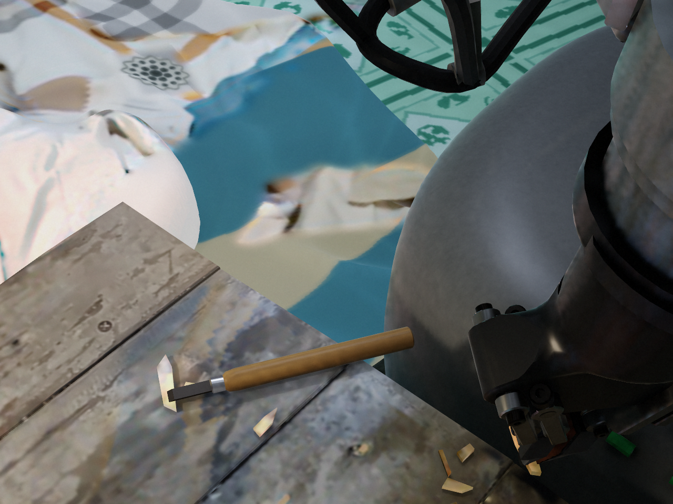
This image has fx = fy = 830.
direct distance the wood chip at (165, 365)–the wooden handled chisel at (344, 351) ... 98 mm
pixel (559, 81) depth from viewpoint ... 666 mm
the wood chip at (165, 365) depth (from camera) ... 452 mm
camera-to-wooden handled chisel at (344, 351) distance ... 450 mm
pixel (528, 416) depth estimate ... 282 mm
